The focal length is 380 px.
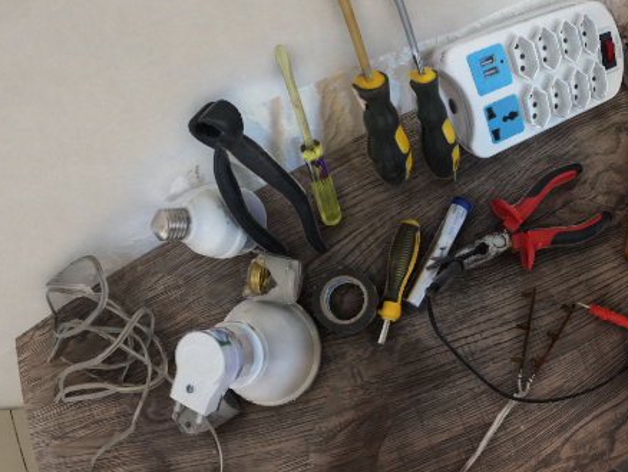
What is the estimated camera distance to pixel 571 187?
27.0 centimetres

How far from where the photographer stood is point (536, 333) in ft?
0.824

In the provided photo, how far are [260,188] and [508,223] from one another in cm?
21.7

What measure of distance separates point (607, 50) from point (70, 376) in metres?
0.642

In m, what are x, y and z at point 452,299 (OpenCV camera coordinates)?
(0.108, 0.048, 0.276)

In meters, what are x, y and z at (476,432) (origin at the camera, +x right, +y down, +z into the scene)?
(0.126, 0.149, 0.244)

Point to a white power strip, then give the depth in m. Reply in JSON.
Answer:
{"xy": [476, 83], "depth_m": 0.248}

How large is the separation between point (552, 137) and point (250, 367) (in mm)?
314

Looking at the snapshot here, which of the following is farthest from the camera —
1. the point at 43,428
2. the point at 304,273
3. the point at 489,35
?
the point at 43,428

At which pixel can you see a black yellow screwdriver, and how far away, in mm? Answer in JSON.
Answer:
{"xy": [442, 162], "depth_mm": 273}

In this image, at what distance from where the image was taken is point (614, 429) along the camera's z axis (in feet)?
0.685

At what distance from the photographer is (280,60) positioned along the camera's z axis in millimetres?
211

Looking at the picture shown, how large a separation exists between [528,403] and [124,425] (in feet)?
1.242

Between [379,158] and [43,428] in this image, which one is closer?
[379,158]

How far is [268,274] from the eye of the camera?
1.009ft

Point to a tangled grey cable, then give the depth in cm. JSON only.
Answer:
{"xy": [112, 386], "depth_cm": 29.7}

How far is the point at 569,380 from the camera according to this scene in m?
0.233

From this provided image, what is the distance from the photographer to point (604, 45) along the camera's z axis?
0.231 m

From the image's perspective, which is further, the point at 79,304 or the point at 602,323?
the point at 79,304

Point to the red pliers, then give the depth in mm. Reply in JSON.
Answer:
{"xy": [555, 175], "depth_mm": 258}

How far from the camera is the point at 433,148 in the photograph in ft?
0.870
